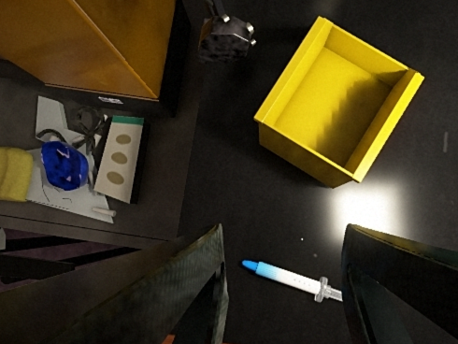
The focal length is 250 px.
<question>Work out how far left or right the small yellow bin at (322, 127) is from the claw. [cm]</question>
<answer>7.1 cm right</answer>
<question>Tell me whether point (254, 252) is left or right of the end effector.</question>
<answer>Left</answer>
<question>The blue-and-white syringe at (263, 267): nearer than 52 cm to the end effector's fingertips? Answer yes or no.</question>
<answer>Yes</answer>
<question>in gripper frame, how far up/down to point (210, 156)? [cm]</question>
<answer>3.6 cm down</answer>
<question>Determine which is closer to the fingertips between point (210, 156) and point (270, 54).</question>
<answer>Point (210, 156)</answer>
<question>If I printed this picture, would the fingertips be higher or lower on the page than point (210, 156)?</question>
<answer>Lower</answer>
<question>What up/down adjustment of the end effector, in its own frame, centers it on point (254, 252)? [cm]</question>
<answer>14.1 cm down</answer>
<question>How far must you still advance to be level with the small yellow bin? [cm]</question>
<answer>Approx. 26.3 cm</answer>
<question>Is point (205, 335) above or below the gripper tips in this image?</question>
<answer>Below</answer>
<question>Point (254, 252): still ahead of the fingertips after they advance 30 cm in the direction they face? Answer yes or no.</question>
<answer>No</answer>
